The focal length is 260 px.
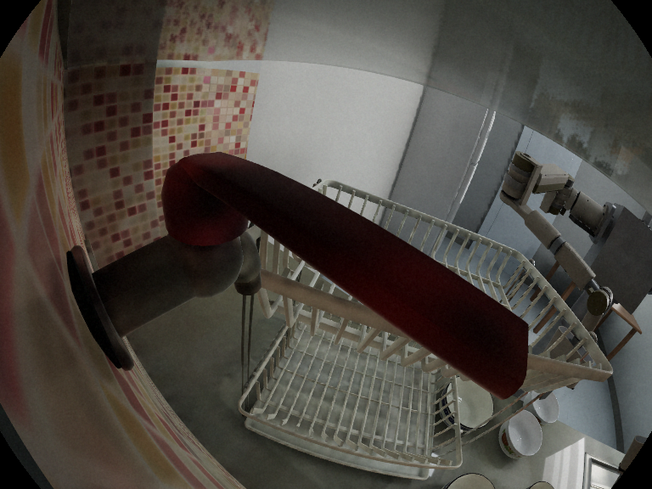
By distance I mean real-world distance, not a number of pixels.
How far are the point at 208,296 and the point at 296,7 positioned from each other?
131 mm

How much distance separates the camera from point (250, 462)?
1.152 ft

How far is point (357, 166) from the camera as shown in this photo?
1.663 m

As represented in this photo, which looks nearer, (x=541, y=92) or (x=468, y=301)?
(x=468, y=301)

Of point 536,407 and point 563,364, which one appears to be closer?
point 563,364

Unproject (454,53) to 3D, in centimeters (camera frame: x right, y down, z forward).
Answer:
(6.6, -9.8, 9.6)

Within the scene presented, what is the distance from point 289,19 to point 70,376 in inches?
6.71

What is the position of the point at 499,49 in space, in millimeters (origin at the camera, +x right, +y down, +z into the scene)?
(68, -77, 65)

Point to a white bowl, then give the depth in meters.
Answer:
(523,434), 0.429 meters

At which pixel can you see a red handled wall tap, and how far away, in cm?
(217, 188), 5.0 cm

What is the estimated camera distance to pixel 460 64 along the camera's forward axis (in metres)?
0.109

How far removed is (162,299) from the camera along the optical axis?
2.53 inches

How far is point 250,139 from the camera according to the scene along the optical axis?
0.862 meters

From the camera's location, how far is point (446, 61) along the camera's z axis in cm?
11.6

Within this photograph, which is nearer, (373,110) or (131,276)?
(131,276)

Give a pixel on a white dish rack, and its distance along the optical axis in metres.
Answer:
(537,372), 0.160 metres

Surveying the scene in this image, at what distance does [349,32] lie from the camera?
0.384ft

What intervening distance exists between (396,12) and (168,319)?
0.720m

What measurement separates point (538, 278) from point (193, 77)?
0.903 meters

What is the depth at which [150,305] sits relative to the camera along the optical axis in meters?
0.062
